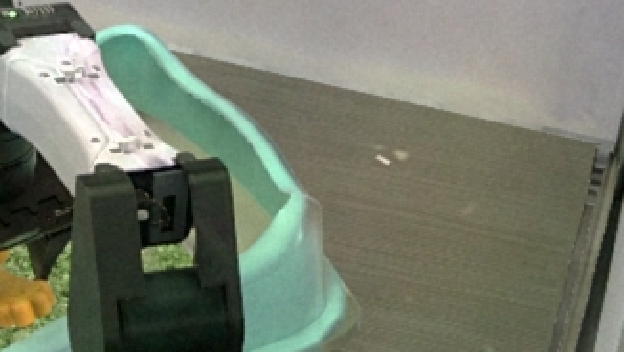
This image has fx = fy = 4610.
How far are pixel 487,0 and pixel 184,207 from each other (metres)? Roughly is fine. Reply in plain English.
Somewhere around 0.9 metres.

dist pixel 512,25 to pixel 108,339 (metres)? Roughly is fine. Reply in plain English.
About 1.0 metres.

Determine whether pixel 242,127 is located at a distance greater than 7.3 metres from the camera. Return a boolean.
false

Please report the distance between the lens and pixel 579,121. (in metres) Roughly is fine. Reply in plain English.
About 3.6 metres from the camera.

